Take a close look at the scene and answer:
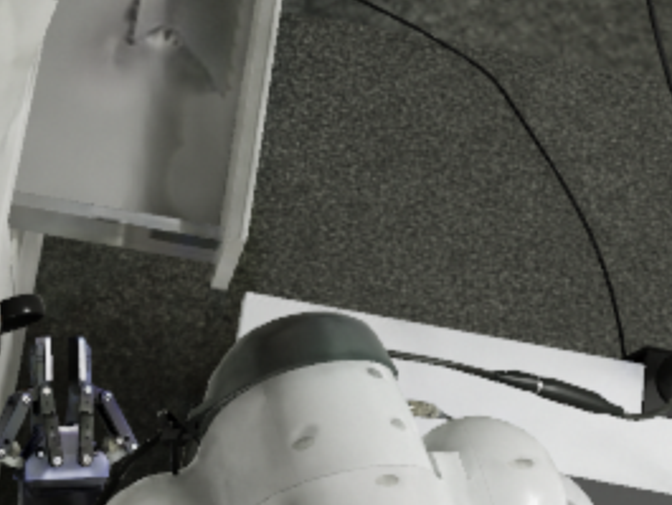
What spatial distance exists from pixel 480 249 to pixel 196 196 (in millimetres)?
883

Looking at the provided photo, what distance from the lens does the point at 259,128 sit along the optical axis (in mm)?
1457

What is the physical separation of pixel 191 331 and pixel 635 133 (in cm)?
81.4

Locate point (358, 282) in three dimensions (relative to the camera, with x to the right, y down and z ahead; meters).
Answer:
(0.034, 0.048, 2.313)

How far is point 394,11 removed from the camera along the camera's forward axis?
8.059 ft

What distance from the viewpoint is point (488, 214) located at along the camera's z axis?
2385 mm

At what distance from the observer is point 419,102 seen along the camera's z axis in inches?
95.21

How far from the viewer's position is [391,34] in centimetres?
244.4

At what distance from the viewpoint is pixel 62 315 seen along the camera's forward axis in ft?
7.245

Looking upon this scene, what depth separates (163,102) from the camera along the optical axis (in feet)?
5.226

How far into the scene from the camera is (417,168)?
238.5 centimetres

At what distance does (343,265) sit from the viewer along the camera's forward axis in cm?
231.6

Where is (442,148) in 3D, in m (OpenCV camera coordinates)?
(0.170, -0.170, 2.403)

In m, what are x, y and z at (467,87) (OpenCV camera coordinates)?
(0.214, -0.272, 2.442)
